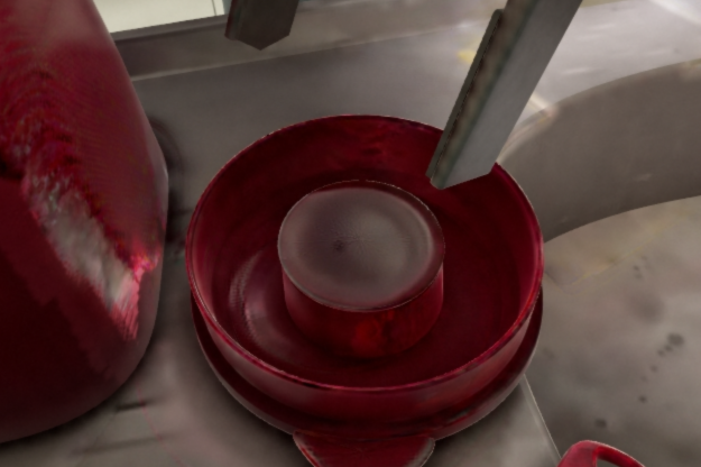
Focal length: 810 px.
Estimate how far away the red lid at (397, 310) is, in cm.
30.4
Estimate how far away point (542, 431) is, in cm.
27.4
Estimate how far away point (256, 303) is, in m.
0.315
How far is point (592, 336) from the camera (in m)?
0.400
